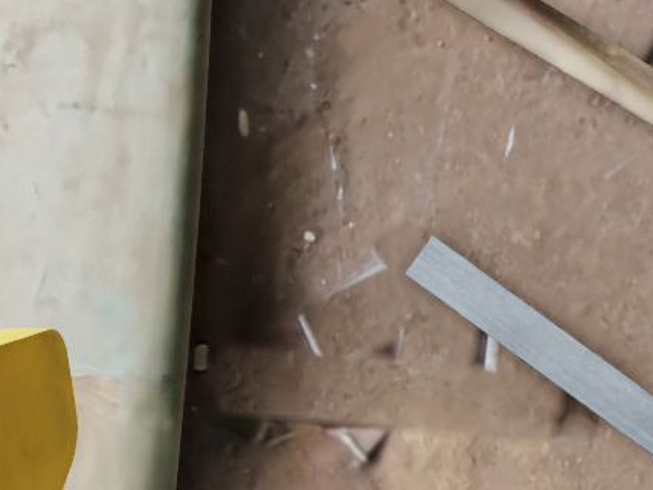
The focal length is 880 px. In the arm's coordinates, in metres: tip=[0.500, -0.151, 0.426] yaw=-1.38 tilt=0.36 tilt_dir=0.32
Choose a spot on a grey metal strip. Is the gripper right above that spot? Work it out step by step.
Grey metal strip: pixel (643, 419)
Spot straight below the gripper: (448, 228)
Gap right in the image ≈ 0.094 m
Gap up in the image ≈ -0.094 m
Image right, in the arm's axes = (cos(yaw), sin(yaw)) = (cos(-1.38), sin(-1.38)) = (0.190, -0.982)
Image up, in the arm's axes = (-sin(yaw), cos(yaw)) = (0.982, 0.190)
Move = gap right × image right + gap up × image up = 0.094 × (0.190, -0.982) + (-0.094) × (0.982, 0.190) = (-0.074, -0.110) m
Target = tip + move = (0.500, -0.151) + (-0.074, -0.110) = (0.426, -0.261) m
Distance to move = √((-0.074)² + (-0.110)²) = 0.133 m
Lined up (within 0.02 m)? 0.133 ≥ 0.02, so no
